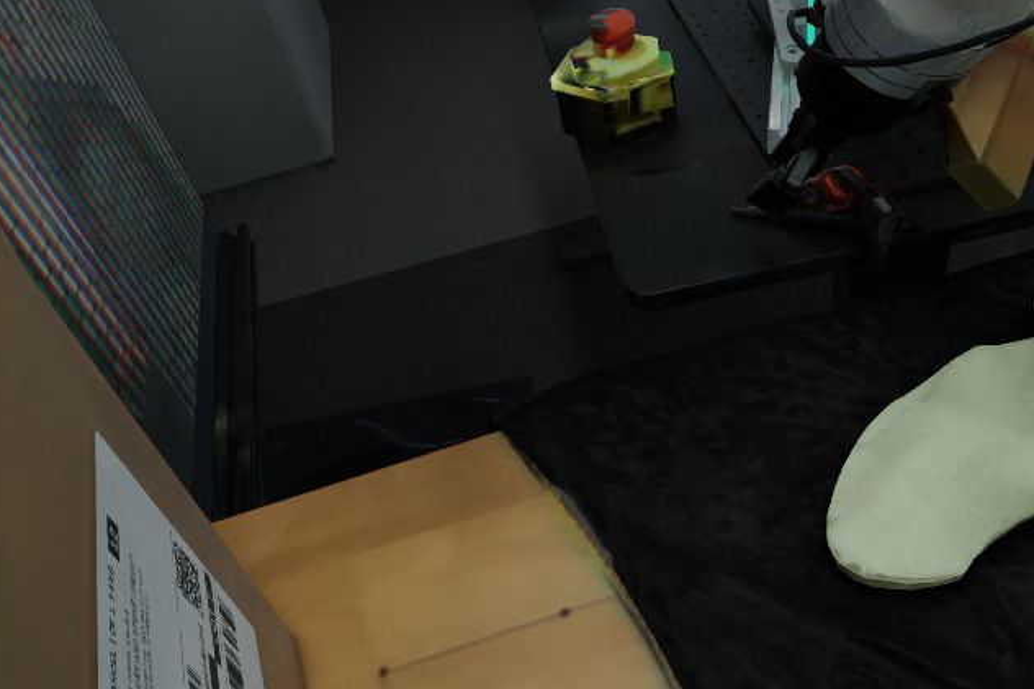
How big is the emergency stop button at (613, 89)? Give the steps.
Physical size ~ 12.7 cm
Opposite edges: (602, 10), (622, 145)
Size in pixels = sqrt((622 - 602)**2 + (145 - 10)**2) = 136 px
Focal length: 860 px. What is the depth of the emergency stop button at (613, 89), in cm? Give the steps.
Distance = focal length * physical size / size in pixels = 860 * 12.7 / 136 = 80.3 cm
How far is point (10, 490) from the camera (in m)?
0.23
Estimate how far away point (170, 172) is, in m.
2.06
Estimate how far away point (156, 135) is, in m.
2.04
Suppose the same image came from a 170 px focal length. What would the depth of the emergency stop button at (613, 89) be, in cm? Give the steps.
Distance = focal length * physical size / size in pixels = 170 * 12.7 / 136 = 15.9 cm
